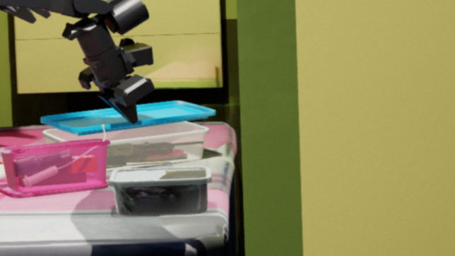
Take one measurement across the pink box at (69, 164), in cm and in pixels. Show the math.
Physical size ≈ 17.4 cm
Opposite edges: (5, 171), (106, 161)
Size in pixels = √((106 - 5)² + (171 - 161)²) = 101 px
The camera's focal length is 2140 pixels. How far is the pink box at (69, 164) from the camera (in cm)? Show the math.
Distance = focal length × physical size / size in pixels = 2140 × 17.4 / 101 = 368.7 cm
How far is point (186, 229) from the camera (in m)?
3.291
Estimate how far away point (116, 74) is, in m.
3.756
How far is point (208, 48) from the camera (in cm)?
433.5
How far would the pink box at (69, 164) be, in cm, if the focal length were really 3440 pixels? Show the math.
Distance = focal length × physical size / size in pixels = 3440 × 17.4 / 101 = 592.6 cm
